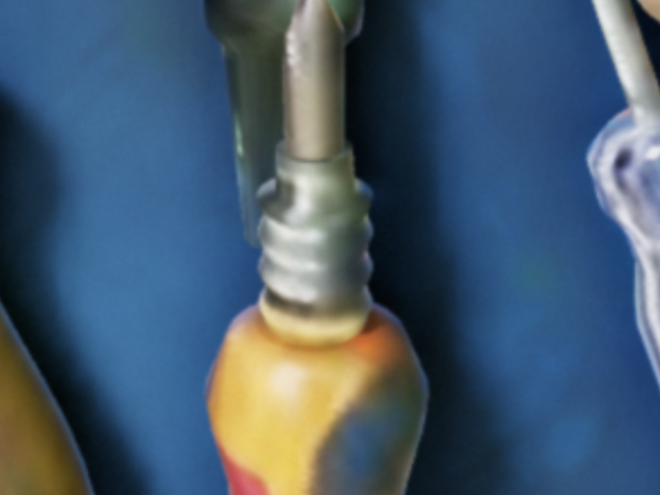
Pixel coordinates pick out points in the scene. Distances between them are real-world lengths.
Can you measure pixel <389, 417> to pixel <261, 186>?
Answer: 0.026 meters
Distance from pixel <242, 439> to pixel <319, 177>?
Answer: 0.027 meters
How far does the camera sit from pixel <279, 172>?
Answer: 0.147 meters
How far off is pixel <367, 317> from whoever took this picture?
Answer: 0.157 meters
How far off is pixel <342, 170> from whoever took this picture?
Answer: 0.146 meters
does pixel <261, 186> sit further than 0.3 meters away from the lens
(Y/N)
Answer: N
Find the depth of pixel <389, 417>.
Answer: 0.152 meters
